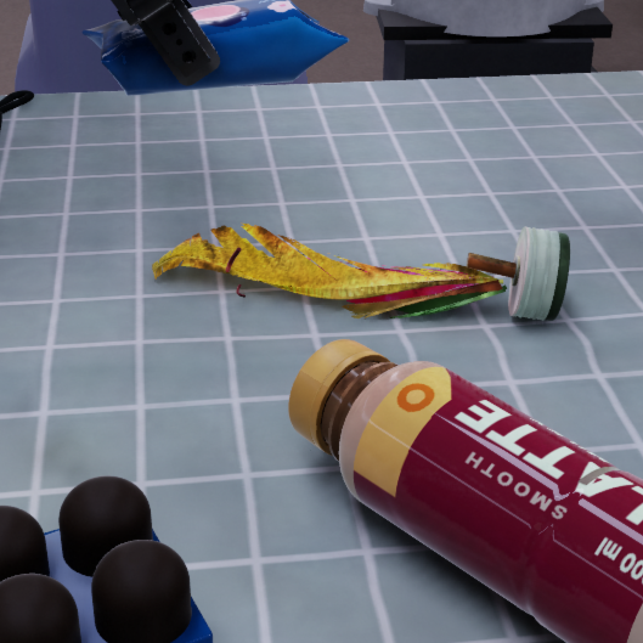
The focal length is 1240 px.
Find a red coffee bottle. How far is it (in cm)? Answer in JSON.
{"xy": [627, 582], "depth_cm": 34.6}
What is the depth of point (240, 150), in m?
0.730
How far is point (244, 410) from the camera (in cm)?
49.6
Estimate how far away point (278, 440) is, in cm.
48.0
